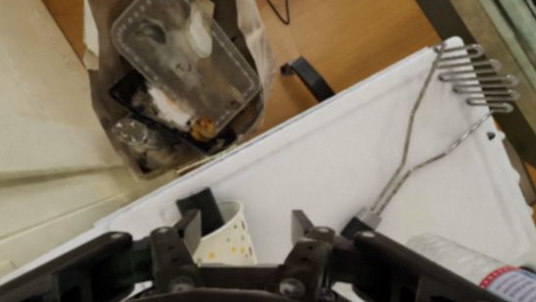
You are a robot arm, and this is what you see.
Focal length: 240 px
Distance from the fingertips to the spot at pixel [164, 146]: 32.6 centimetres.
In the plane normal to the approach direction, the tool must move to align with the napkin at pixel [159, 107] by 16.2 centimetres to the left and 11.6 centimetres up.
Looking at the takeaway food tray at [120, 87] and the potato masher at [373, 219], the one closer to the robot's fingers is the potato masher.
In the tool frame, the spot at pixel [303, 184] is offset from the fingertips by 6.3 centimetres to the right, 0.5 centimetres up and 11.5 centimetres forward.
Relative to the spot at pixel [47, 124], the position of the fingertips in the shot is lower.
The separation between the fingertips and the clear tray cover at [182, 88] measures 37.3 centimetres.
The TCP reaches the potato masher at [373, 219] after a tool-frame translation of 13.4 centimetres to the right, 2.8 centimetres down and 9.1 centimetres forward.
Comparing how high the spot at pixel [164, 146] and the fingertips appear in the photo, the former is higher.
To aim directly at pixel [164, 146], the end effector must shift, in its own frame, up.
